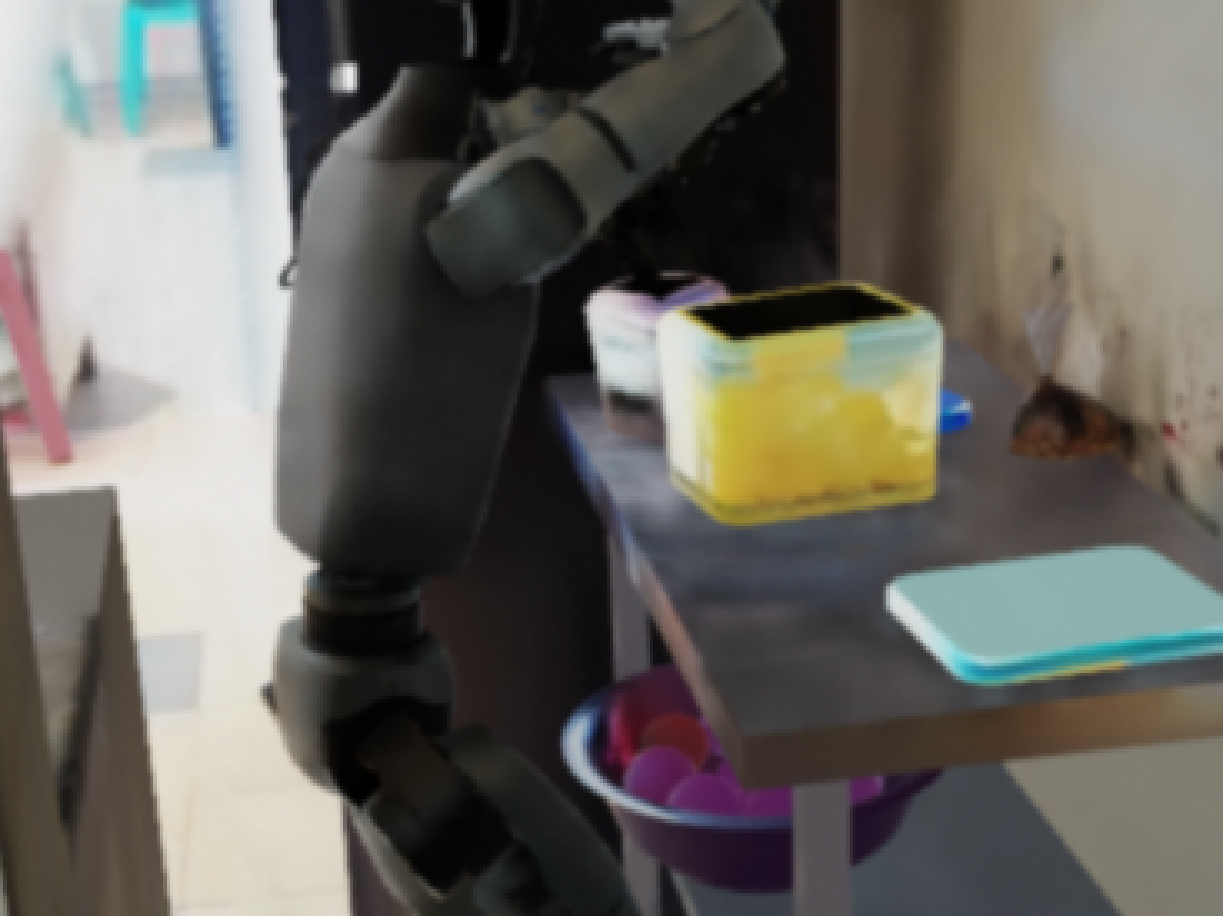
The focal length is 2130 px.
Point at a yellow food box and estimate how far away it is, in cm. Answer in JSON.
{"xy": [864, 374], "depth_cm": 157.4}
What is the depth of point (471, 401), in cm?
143.9
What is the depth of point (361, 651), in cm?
152.4
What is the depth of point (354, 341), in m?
1.42
